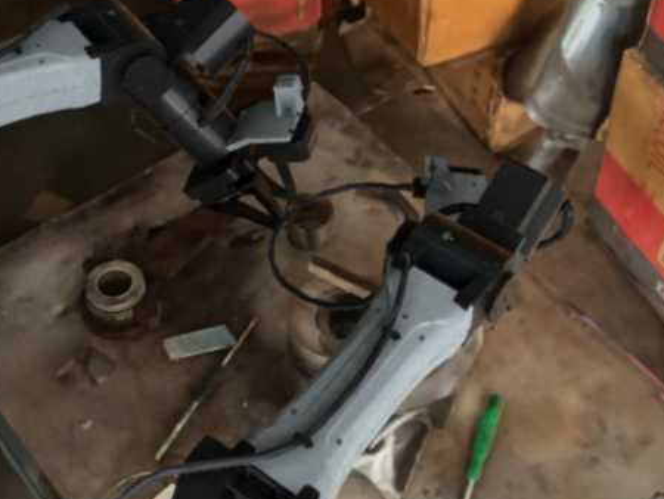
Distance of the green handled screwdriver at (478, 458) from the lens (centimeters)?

111.0cm

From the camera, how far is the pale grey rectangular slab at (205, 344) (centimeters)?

119.2cm

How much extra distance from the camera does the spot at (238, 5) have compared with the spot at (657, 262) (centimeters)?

28.0cm

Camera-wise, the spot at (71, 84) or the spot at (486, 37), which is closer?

The spot at (71, 84)

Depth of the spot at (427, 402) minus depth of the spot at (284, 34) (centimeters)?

-91.5cm

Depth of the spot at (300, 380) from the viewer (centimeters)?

108.5cm

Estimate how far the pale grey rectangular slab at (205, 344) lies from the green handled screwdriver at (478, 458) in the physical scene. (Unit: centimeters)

33.1cm

